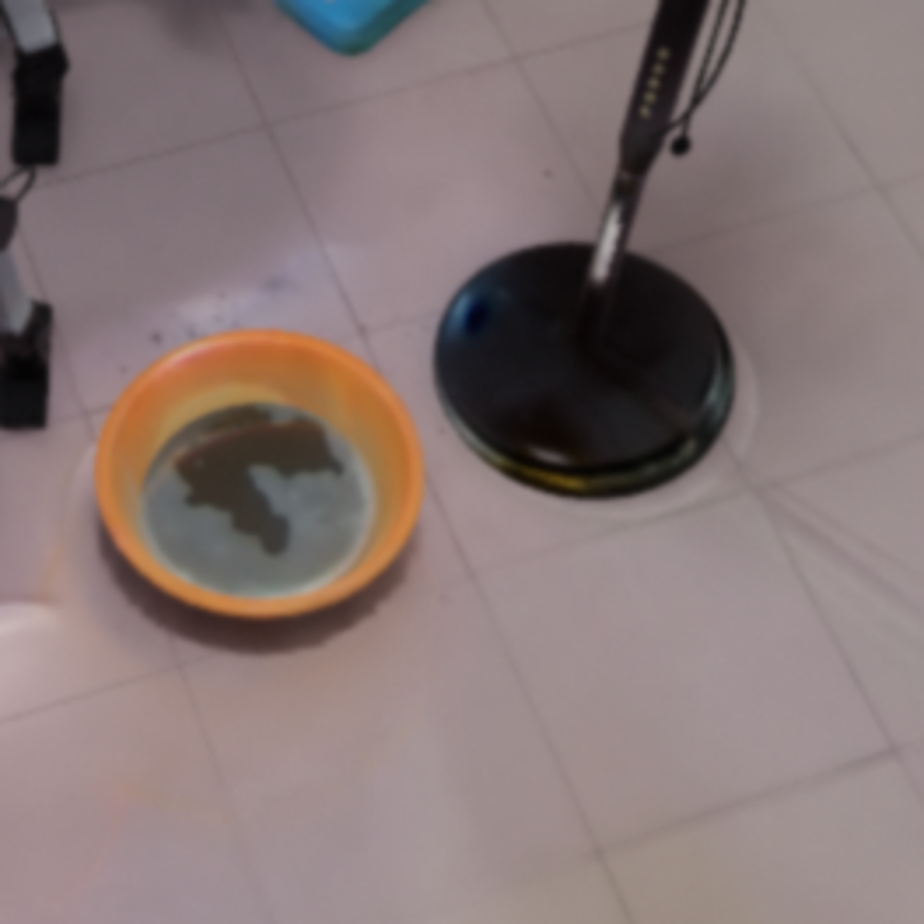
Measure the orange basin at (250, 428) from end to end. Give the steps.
Physical size ~ 41.4 cm
Opposite edges: (95, 472), (423, 472)
Size in the image = 423 - 95 = 328 px
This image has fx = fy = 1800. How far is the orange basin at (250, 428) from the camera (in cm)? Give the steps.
Distance from the camera = focal length * physical size / size in the image = 1800 * 41.4 / 328 = 227.2 cm
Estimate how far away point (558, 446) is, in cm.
238.2
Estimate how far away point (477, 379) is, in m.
2.429
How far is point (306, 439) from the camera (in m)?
2.403
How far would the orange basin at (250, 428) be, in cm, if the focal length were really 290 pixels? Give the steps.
Distance from the camera = focal length * physical size / size in the image = 290 * 41.4 / 328 = 36.6 cm
